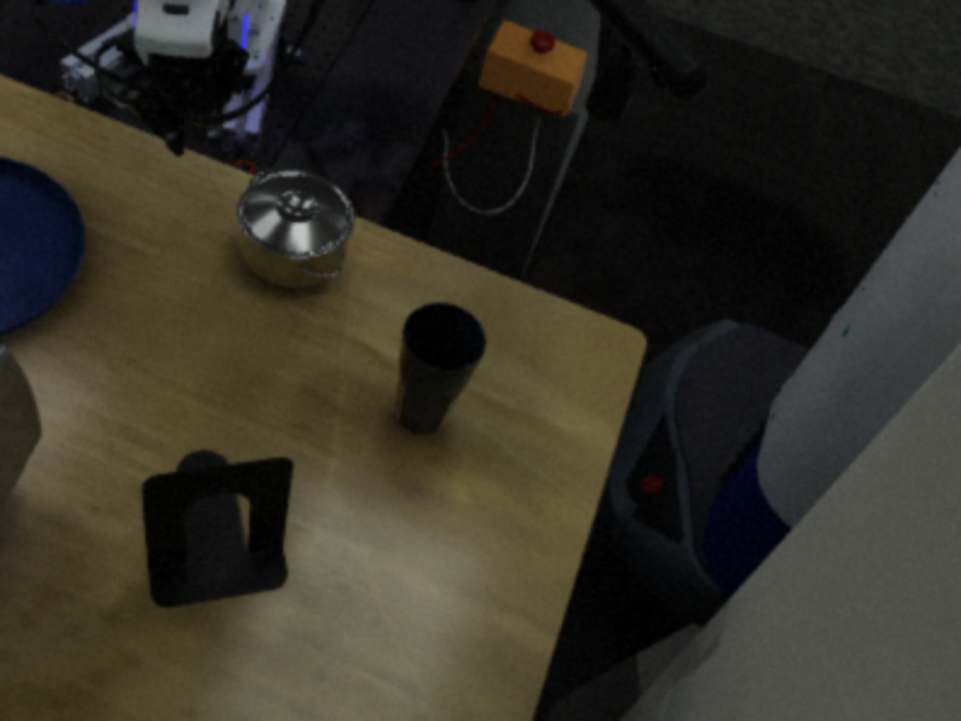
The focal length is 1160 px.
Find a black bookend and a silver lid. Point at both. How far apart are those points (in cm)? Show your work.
Black bookend: pixel (199, 535), depth ≈ 101.3 cm
Silver lid: pixel (323, 221), depth ≈ 118.5 cm
Gap across the image ≈ 29.6 cm
Depth gap = 118.5 - 101.3 = 17.2 cm
Total distance = √(gap across the image² + depth gap²) = √(29.6² + 17.2²) = 34.2 cm
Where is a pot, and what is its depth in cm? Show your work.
Pixel: (289, 274)
Opposite edges: (242, 255), (343, 262)
Apparent size = √((343 - 242)² + (262 - 255)²) = 101 px
Actual size ≈ 10.6 cm
Depth = focal length · actual size / apparent size = 1160 · 10.6 / 101 = 121.7 cm
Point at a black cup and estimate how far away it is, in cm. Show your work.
Pixel: (432, 390)
Opposite edges: (399, 352), (466, 385)
Apparent size = √((466 - 399)² + (385 - 352)²) = 75 px
Actual size ≈ 6.8 cm
Depth = focal length · actual size / apparent size = 1160 · 6.8 / 75 = 105.2 cm
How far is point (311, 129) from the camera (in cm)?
148.6
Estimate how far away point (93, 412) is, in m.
1.079
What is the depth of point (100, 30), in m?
1.534
